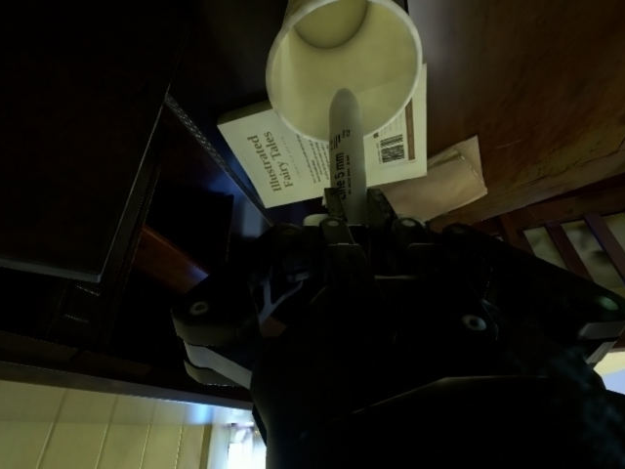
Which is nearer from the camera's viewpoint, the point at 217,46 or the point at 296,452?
the point at 296,452

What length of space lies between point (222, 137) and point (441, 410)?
34.7cm

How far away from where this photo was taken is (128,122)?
0.509 feet

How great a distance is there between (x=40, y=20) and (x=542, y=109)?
449 mm

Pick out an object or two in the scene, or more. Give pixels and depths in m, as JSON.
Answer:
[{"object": "grey marker", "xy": [353, 162], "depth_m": 0.168}]

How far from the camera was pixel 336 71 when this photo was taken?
248 millimetres

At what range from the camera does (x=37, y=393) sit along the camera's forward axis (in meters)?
0.18

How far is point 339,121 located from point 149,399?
23.0cm

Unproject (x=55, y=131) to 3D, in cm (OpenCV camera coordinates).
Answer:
(-11.3, -4.5, 13.2)

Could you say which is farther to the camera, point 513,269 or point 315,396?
point 513,269

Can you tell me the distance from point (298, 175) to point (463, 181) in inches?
8.47

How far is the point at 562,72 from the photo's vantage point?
324mm

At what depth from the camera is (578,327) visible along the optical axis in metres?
0.09

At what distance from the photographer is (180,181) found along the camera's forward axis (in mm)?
388

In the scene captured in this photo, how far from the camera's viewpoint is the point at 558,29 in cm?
28.7

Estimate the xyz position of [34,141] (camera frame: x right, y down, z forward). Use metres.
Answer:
(-0.116, -0.039, 0.125)

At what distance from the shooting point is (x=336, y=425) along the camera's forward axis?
4.7 centimetres

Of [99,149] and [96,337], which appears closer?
[99,149]
